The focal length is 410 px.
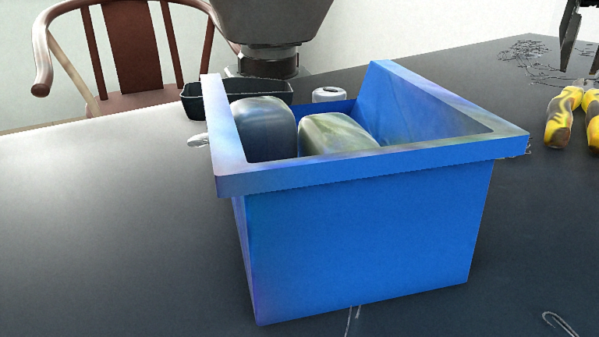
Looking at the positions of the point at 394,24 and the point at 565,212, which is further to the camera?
the point at 394,24

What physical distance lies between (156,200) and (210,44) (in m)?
1.183

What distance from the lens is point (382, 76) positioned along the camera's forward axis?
26.5cm

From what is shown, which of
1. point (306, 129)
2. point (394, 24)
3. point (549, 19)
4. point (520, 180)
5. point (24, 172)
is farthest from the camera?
point (394, 24)

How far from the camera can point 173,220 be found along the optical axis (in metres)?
0.259

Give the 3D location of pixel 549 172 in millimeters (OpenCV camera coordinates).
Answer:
(185, 3, 303)

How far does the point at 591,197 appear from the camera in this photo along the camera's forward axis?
273mm

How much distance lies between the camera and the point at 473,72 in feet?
1.789

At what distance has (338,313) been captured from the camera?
0.190m

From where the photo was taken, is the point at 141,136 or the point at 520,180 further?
the point at 141,136

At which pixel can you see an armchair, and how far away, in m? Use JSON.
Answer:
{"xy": [132, 43], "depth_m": 1.413}

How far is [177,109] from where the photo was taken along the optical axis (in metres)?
0.441

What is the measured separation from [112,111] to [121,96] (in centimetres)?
16.6

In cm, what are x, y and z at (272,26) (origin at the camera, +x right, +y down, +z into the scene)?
(-3.6, -18.7, 54.2)

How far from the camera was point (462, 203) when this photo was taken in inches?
7.08

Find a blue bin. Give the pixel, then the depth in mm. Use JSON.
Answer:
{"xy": [441, 140], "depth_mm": 162}

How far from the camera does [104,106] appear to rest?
4.533ft

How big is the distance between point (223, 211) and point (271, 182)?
12.9 cm

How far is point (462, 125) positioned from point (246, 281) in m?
0.130
